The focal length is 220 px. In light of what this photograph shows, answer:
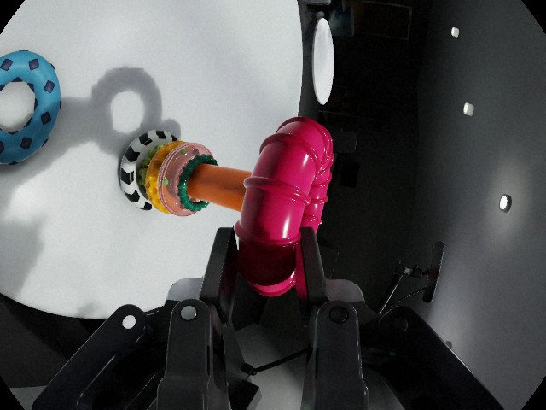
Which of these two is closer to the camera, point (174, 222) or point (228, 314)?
point (228, 314)

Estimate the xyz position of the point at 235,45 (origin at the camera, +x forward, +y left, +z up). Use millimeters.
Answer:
(337, 71, 298)

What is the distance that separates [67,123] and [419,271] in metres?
0.754

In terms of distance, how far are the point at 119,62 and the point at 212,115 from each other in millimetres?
192

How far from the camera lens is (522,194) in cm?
85.4

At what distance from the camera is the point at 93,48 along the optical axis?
0.134m

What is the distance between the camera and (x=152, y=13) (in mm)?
174

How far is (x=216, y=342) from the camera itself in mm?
62

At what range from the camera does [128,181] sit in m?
0.212

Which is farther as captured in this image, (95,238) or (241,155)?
(241,155)

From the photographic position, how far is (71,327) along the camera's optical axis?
86.5 centimetres

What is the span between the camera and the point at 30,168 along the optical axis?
0.375ft

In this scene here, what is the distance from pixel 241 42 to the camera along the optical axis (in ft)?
1.149

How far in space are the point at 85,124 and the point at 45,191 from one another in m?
0.081

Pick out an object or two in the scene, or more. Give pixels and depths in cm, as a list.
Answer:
- translucent pink ring [171,160]: 19.6 cm
- dark green ring [181,184]: 20.1 cm
- blue ring [45,110]: 10.1 cm

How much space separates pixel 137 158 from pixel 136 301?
21.4 centimetres

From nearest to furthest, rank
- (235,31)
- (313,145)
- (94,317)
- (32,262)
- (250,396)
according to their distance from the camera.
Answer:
(313,145), (32,262), (94,317), (235,31), (250,396)

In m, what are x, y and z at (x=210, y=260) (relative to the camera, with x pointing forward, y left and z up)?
(0.075, 0.022, -0.020)
